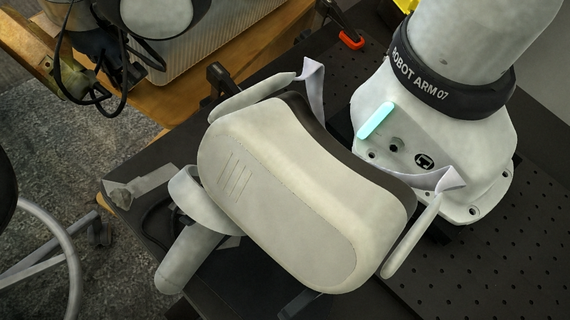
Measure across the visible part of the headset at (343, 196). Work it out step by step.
Real size ≈ 18.3 cm
Edges: (225, 100), (410, 251)
Size in pixels = √((410 - 225)² + (251 - 100)²) = 239 px
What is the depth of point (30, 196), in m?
1.247
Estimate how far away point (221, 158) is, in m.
0.326
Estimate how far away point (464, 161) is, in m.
0.464
